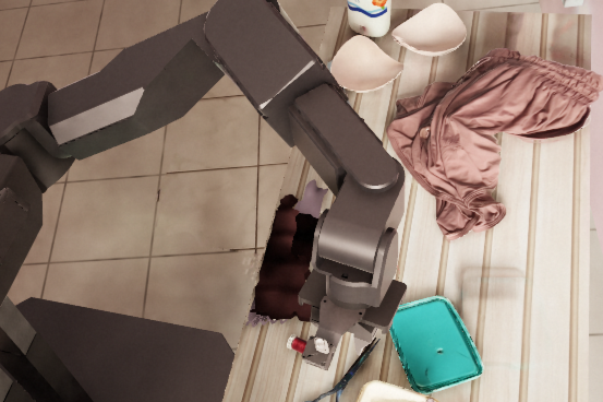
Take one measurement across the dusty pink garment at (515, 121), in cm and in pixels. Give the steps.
Real size: about 31.2 cm
Edge pixels: (415, 181), (597, 74)
Apparent size = sqrt((597 - 415)^2 + (181 - 74)^2) = 211 px
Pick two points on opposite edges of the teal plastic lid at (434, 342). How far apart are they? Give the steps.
Real size: about 9.6 cm
Edge pixels: (399, 356), (467, 330)
Apparent size = sqrt((467 - 399)^2 + (356 - 330)^2) = 73 px
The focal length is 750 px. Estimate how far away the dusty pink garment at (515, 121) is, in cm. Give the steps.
Depth = focal length * real size / apparent size = 750 * 31.2 / 211 = 110.9 cm
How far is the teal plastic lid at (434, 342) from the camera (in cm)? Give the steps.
Depth = focal length * real size / apparent size = 750 * 9.6 / 73 = 98.6 cm
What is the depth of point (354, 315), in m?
0.78
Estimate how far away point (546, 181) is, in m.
1.10
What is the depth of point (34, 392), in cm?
143.3
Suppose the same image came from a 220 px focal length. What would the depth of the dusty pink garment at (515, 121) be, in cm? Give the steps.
Depth = focal length * real size / apparent size = 220 * 31.2 / 211 = 32.5 cm
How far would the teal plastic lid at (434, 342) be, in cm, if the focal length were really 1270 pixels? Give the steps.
Depth = focal length * real size / apparent size = 1270 * 9.6 / 73 = 167.0 cm
